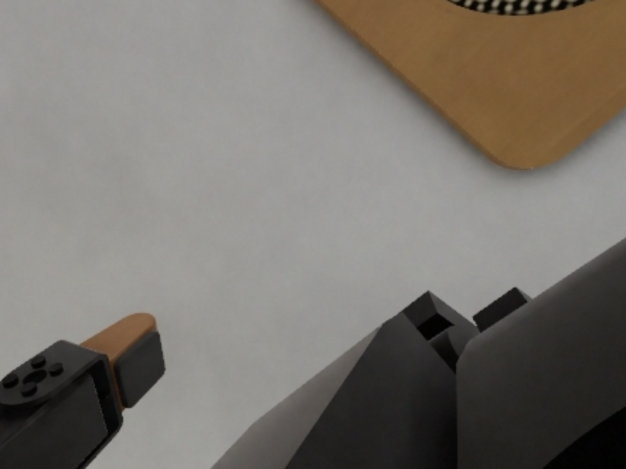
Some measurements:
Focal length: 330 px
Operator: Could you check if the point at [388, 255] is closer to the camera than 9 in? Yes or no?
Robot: Yes.
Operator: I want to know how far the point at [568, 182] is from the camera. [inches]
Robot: Around 5.1 in.
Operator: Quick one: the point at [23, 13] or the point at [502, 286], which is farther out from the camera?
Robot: The point at [23, 13].
